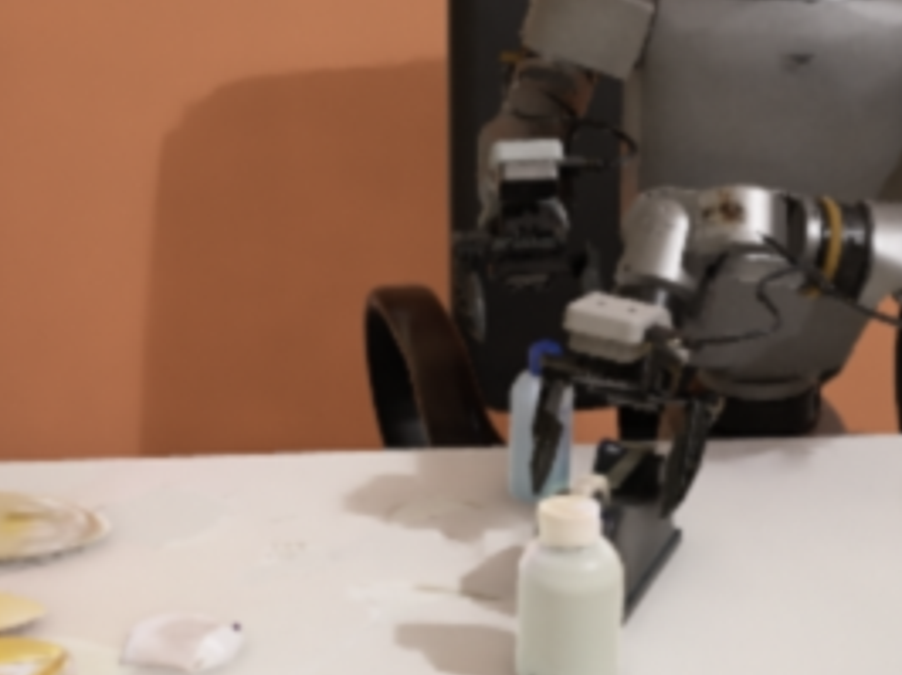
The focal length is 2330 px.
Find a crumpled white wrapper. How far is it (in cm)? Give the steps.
Position in the image: (211, 646)
Endpoints: (125, 636), (240, 646)
Apparent size = sqrt((240 - 125)^2 + (646 - 636)^2) = 115 px
Real size ≈ 7.1 cm
Distance = focal length * real size / apparent size = 2330 * 7.1 / 115 = 143.9 cm
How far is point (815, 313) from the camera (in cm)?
165.1
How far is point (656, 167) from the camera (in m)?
1.61
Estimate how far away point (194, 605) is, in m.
1.47
